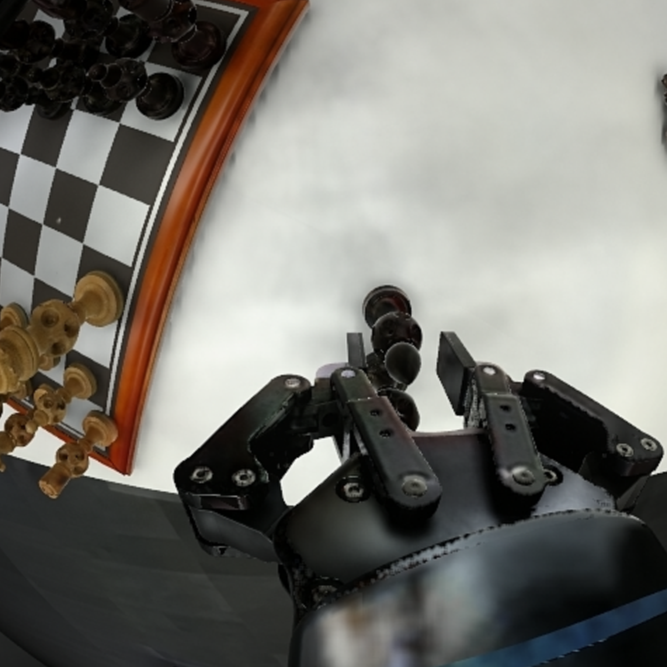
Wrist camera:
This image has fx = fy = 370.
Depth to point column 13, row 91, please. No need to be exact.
Approximately 11 centimeters.

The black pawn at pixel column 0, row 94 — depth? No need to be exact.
Around 11 centimeters.

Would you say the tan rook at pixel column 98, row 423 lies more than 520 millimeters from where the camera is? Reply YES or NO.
NO

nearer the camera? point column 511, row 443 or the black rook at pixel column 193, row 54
Point column 511, row 443 is closer to the camera.

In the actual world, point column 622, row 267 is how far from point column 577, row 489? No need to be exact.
My estimate is 22 centimeters.

